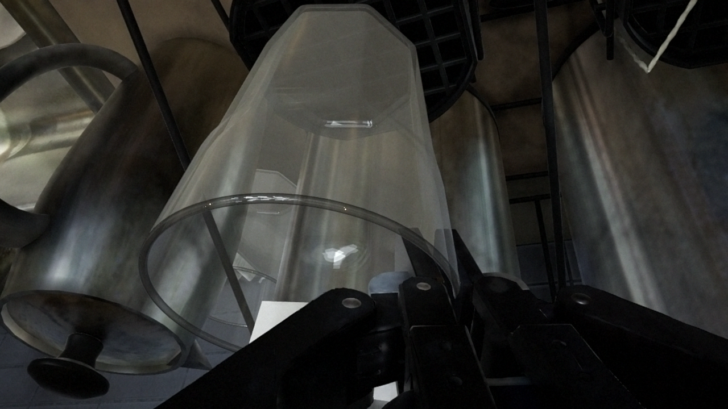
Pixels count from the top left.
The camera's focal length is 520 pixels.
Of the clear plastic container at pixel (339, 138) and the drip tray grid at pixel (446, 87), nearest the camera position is the clear plastic container.
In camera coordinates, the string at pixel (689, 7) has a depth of 21.0 cm.
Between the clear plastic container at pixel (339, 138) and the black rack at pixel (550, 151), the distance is 14.4 cm.
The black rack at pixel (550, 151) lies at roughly 24.4 cm from the camera.
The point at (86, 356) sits 25.2 cm from the camera.
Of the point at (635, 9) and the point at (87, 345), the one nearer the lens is the point at (635, 9).
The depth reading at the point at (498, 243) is 28.0 cm.
